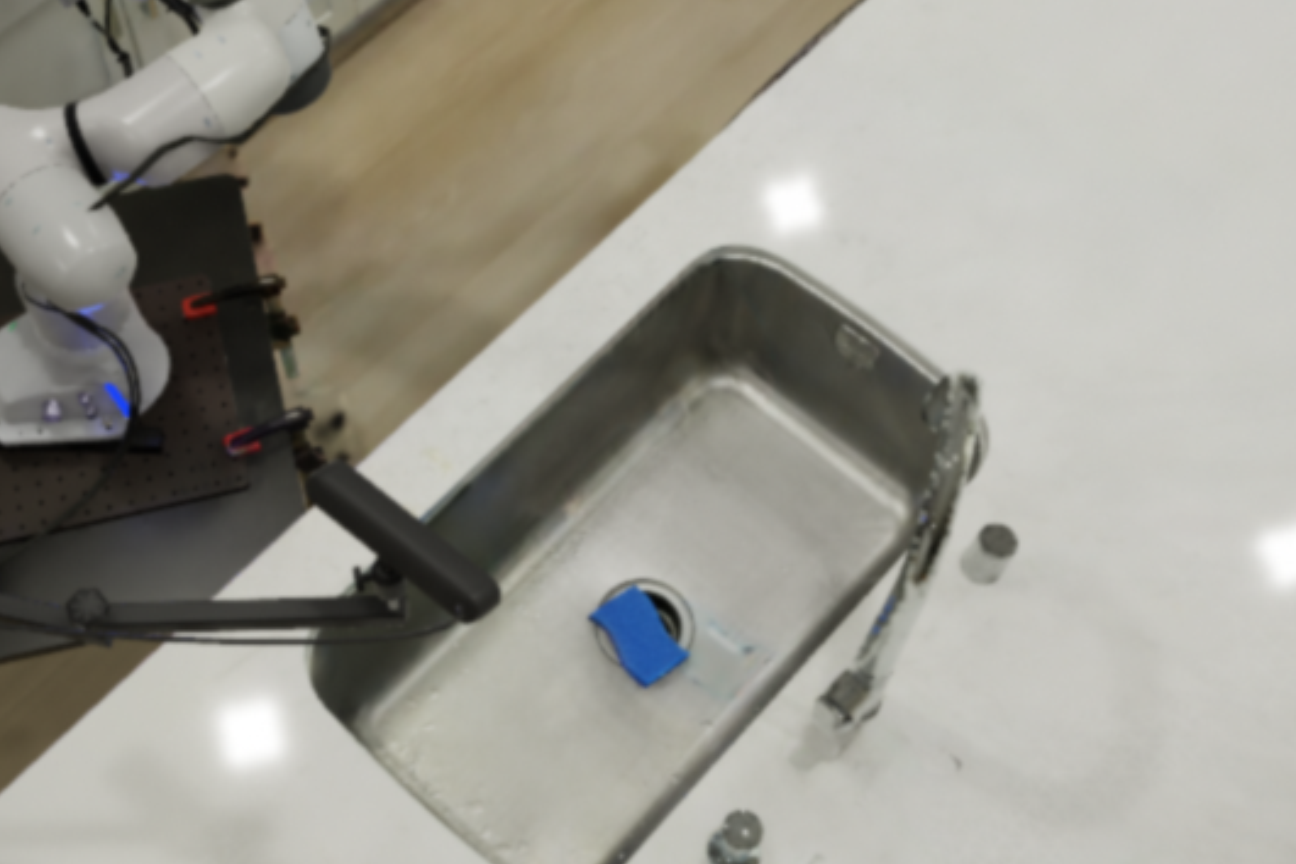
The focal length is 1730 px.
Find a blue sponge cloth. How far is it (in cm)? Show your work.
Location: (638, 613)
Edge pixels: (610, 599), (666, 673)
Span in pixels = sqrt((666 - 610)**2 + (673 - 599)**2) = 93 px
True span ~ 11.2 cm
Distance = focal length * true span / span in pixels = 1730 * 11.2 / 93 = 208.3 cm
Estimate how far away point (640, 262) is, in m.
2.02
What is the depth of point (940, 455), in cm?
145.6
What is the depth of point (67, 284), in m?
1.67
